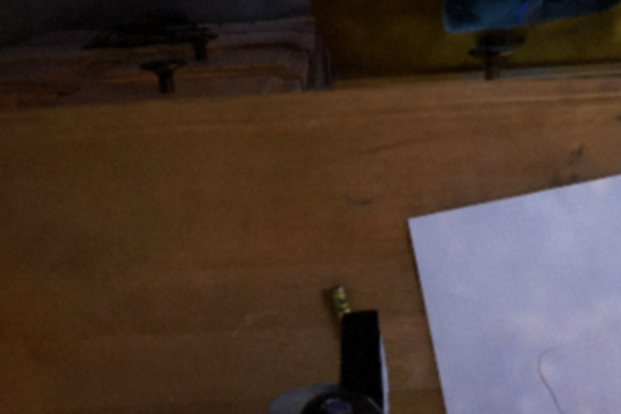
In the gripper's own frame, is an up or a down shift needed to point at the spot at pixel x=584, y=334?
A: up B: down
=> B
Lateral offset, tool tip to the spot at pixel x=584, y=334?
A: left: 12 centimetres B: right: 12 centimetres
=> B
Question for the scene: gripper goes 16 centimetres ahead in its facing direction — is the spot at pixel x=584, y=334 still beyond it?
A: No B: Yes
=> B
